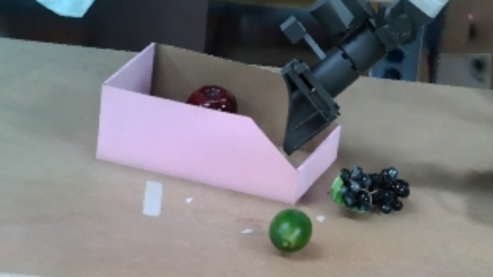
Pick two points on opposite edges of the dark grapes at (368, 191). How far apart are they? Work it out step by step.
Physical size ≈ 5.5 cm
Opposite edges: (368, 173), (368, 212)
Apparent size = 212 - 173 = 39 px
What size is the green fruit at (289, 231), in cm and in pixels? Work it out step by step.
Physical size ≈ 6.2 cm
Opposite edges: (289, 209), (289, 252)
Apparent size = 252 - 209 = 43 px
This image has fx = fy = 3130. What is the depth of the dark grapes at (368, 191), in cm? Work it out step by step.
Distance = focal length · physical size / apparent size = 3130 · 5.5 / 39 = 441.4 cm
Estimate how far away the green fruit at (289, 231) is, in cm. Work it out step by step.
Distance = focal length · physical size / apparent size = 3130 · 6.2 / 43 = 451.3 cm
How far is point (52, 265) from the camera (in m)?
4.192
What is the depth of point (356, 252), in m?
4.350
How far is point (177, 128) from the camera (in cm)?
449.4
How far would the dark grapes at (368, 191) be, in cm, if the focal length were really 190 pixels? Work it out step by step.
Distance = focal length · physical size / apparent size = 190 · 5.5 / 39 = 26.8 cm
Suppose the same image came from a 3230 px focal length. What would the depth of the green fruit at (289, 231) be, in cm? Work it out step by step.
Distance = focal length · physical size / apparent size = 3230 · 6.2 / 43 = 465.7 cm
